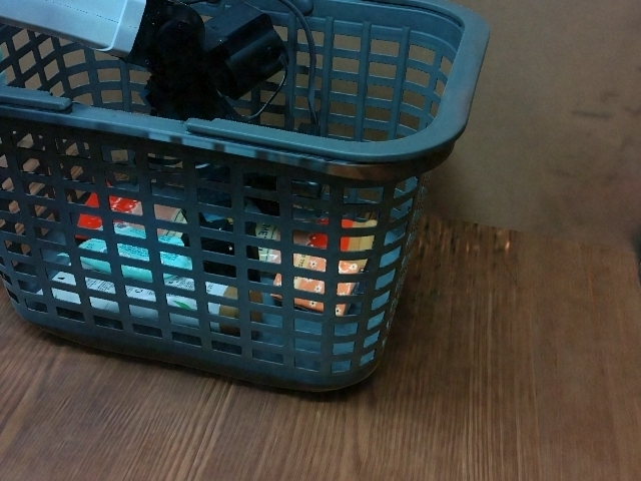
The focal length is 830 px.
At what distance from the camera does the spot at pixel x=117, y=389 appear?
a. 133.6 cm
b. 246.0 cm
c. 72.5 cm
c
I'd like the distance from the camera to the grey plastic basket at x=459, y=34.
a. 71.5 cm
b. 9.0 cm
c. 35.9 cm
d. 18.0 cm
a
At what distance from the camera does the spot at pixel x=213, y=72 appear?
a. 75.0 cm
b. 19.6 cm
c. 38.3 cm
a
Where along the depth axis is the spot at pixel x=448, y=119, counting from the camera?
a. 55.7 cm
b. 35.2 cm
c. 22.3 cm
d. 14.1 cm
a
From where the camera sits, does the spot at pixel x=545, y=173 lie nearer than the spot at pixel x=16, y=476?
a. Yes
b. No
b
